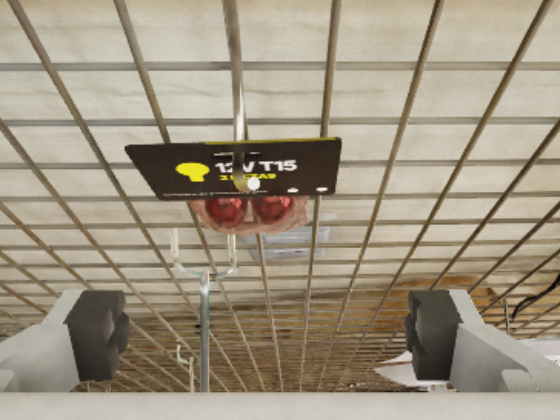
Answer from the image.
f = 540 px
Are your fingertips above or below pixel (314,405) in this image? above
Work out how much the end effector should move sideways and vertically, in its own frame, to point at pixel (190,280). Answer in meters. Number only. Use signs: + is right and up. (-0.050, -0.073)
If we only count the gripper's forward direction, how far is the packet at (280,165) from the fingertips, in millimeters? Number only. 23
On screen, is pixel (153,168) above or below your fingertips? above
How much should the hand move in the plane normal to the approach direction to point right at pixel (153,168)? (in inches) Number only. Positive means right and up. (-1.3, 1.3)
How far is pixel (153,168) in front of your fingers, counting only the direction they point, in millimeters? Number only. 21
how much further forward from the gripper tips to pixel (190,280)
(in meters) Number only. 0.127
